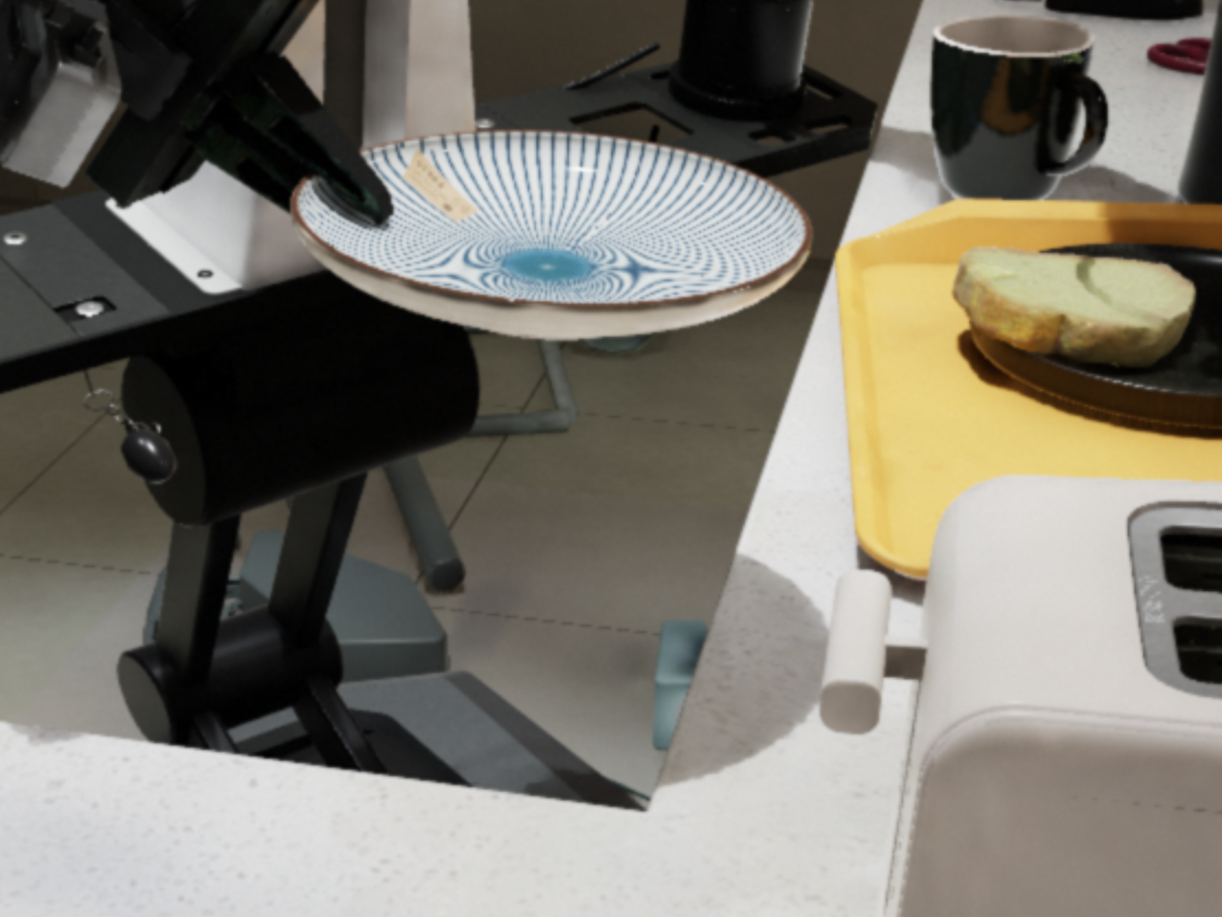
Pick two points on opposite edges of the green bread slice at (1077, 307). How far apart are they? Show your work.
Physical size ≈ 11.1 cm
Endpoints: (952, 295), (1188, 319)
Apparent size = √((1188 − 952)² + (319 − 295)²) = 237 px
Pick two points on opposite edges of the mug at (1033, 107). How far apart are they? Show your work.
Physical size ≈ 10.4 cm
Endpoints: (930, 107), (1107, 107)
Apparent size = 1107 − 930 = 177 px
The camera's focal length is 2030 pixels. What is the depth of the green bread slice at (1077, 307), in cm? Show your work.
Depth = focal length × physical size / apparent size = 2030 × 11.1 / 237 = 95.1 cm
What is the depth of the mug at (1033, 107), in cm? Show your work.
Depth = focal length × physical size / apparent size = 2030 × 10.4 / 177 = 119.3 cm
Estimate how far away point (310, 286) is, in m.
1.090
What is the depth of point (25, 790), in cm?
67.7
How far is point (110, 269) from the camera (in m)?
1.086
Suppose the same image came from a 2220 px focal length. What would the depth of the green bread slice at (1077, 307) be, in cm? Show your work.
Depth = focal length × physical size / apparent size = 2220 × 11.1 / 237 = 104.0 cm
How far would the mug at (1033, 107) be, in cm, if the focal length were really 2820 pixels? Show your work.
Depth = focal length × physical size / apparent size = 2820 × 10.4 / 177 = 165.7 cm
